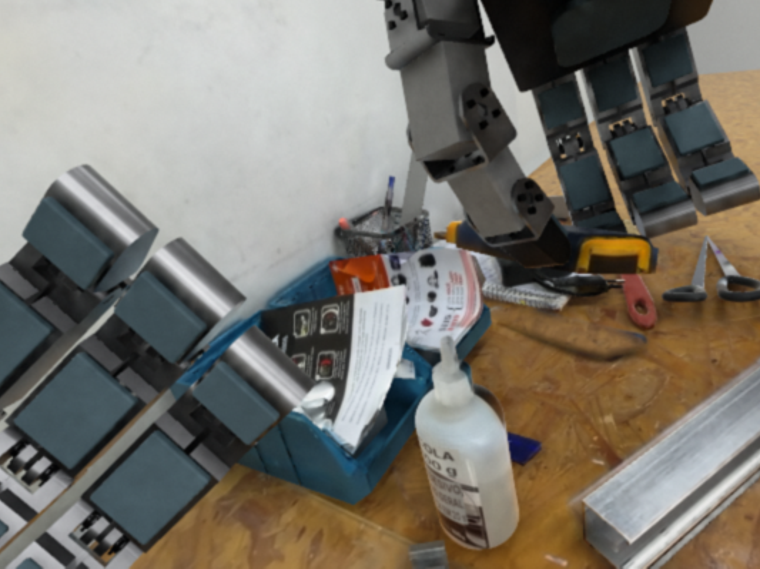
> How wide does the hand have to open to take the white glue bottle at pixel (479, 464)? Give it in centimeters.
4.6
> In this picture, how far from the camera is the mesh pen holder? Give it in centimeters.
55.5
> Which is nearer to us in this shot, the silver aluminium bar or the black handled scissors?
silver aluminium bar
